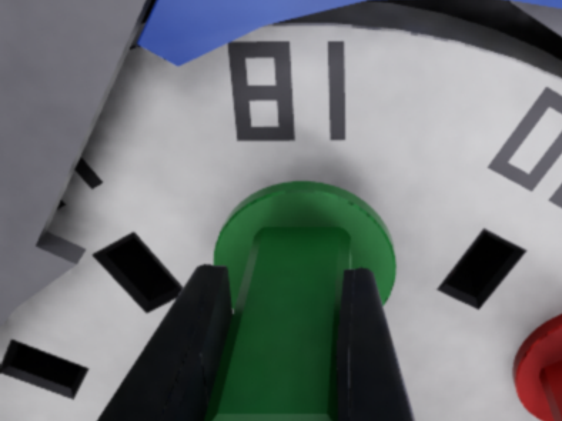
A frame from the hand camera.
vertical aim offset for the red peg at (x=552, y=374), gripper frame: 23 millimeters down.
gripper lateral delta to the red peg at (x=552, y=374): 39 millimeters to the right.
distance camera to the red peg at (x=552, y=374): 112 millimeters.
